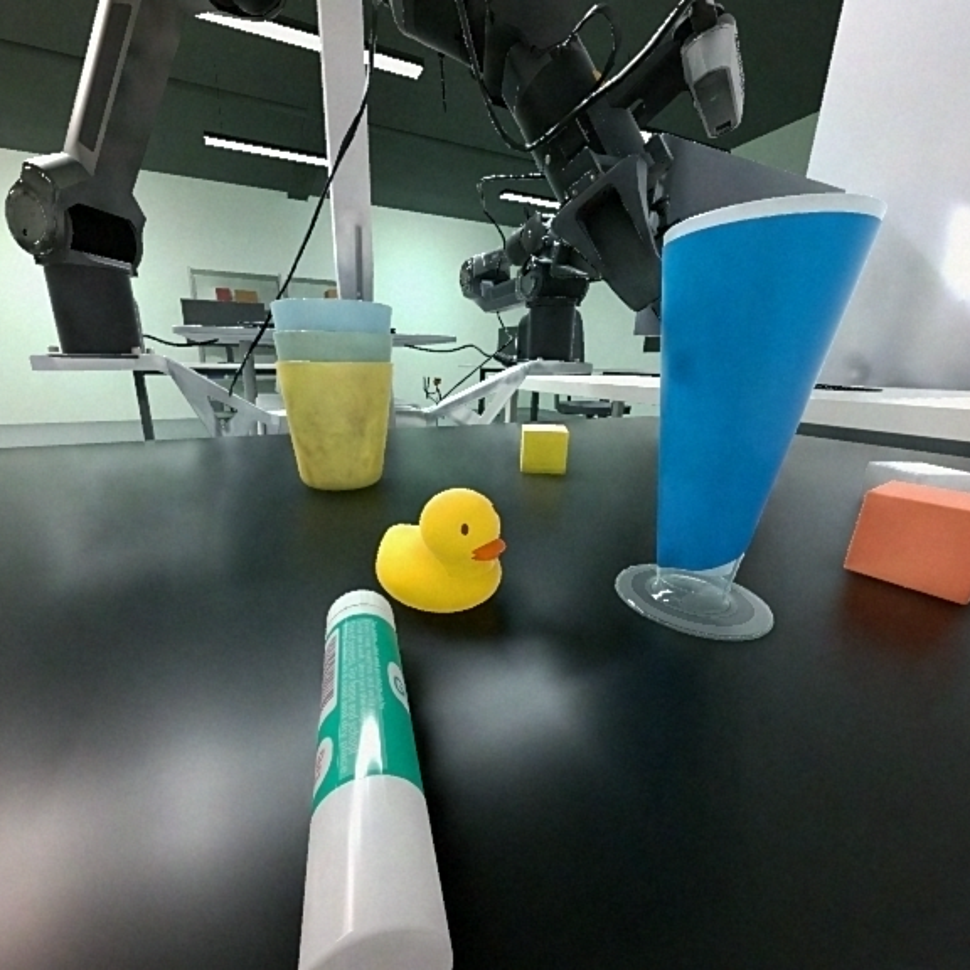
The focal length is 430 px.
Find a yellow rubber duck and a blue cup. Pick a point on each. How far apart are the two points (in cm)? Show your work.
Yellow rubber duck: pixel (470, 544), depth ≈ 13.4 cm
Blue cup: pixel (777, 317), depth ≈ 11.3 cm
Offset in the image plane ≈ 10.1 cm
Depth offset = 13.4 - 11.3 = 2.1 cm
Distance = sqrt(offset in the image plane^2 + depth offset^2) = sqrt(10.1^2 + 2.1^2) = 10.3 cm
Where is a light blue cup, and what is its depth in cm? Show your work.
Location: (361, 320)
Edges: (272, 313), (390, 317)
Size in the image = sqrt((390 - 272)^2 + (317 - 313)^2) = 118 px
Actual size ≈ 7.0 cm
Depth = focal length * actual size / size in the image = 430 * 7.0 / 118 = 25.5 cm
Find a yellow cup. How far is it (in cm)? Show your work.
Location: (337, 394)
Edges: (335, 362), (335, 490)
Size in the image = 490 - 362 = 128 px
Actual size ≈ 8.1 cm
Depth = focal length * actual size / size in the image = 430 * 8.1 / 128 = 27.2 cm
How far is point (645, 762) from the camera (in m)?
0.094
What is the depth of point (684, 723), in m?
0.105
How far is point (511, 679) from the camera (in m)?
0.118
